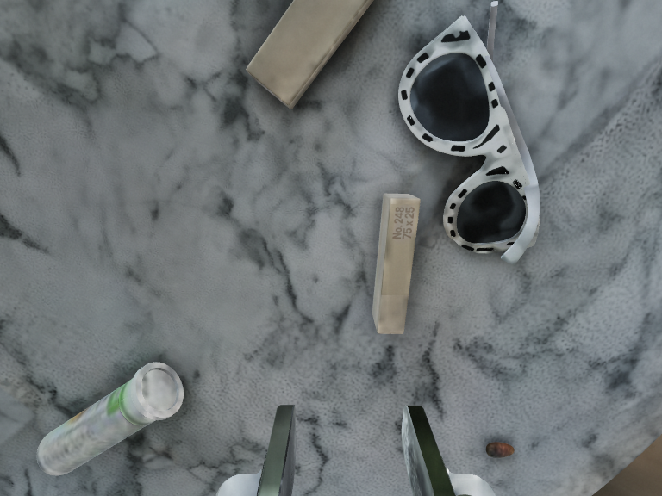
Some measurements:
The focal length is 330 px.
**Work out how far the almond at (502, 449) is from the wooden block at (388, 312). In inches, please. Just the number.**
5.8

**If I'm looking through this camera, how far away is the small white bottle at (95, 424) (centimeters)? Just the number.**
19.0

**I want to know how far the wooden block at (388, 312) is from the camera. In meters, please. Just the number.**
0.177

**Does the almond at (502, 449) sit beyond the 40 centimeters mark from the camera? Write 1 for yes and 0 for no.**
0

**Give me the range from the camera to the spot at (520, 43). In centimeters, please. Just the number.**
16.5

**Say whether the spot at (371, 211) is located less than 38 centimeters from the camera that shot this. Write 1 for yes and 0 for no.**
1

